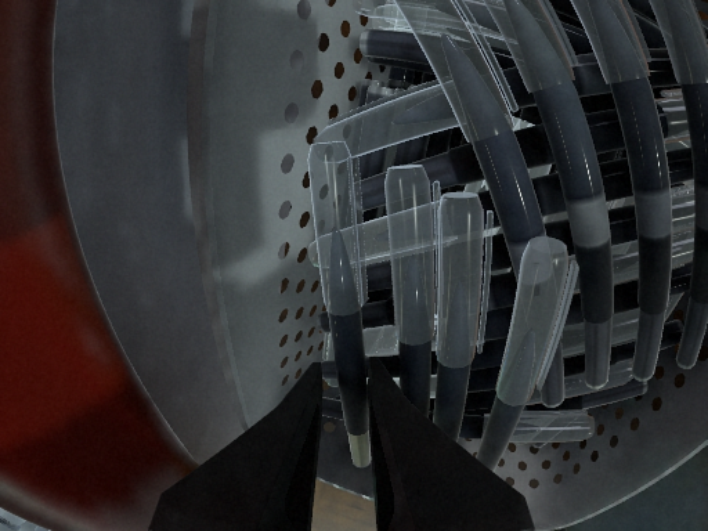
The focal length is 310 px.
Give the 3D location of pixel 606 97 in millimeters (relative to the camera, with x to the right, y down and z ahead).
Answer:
(65, -43, 52)

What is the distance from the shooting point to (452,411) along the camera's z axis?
0.287 feet

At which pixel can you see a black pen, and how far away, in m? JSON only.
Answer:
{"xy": [649, 217], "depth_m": 0.047}

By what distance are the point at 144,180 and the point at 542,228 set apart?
0.103 metres

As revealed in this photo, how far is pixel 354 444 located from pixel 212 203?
0.108 metres

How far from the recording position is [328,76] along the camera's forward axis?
79mm

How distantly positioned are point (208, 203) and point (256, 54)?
3.5 cm

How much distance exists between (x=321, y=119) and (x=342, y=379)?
0.272 ft

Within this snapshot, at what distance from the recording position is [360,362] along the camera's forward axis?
96 mm

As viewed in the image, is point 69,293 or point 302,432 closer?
point 69,293

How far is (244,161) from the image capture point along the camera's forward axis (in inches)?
2.59

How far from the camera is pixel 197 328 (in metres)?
0.125

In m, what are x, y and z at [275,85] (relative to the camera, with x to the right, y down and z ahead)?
(-0.018, -0.043, 0.063)

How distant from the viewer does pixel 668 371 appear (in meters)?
0.070

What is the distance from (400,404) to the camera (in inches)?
2.76

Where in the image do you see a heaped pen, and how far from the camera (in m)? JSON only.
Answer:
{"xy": [578, 425], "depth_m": 0.084}

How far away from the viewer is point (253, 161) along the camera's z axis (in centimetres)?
6.9

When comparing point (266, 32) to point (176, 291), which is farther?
point (176, 291)
